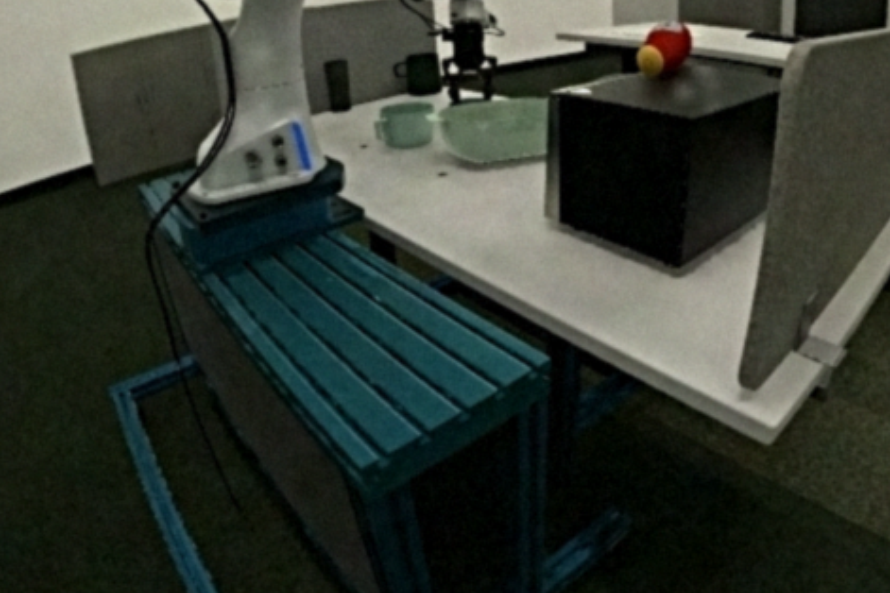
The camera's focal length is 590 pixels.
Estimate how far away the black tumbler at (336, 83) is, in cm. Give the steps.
Real span ≈ 15.7 cm
Endpoints: (335, 60), (339, 113)
Apparent span = √((339 − 335)² + (113 − 60)²) = 53 px
Distance = focal length × real span ÷ apparent span = 590 × 15.7 ÷ 53 = 174.8 cm
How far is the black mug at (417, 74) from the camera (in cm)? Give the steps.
Real span ≈ 15.0 cm
Endpoints: (394, 74), (442, 74)
Apparent span = 442 − 394 = 48 px
Distance = focal length × real span ÷ apparent span = 590 × 15.0 ÷ 48 = 184.4 cm
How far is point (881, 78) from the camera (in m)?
0.561
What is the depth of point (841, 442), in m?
1.102
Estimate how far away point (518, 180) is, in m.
1.075
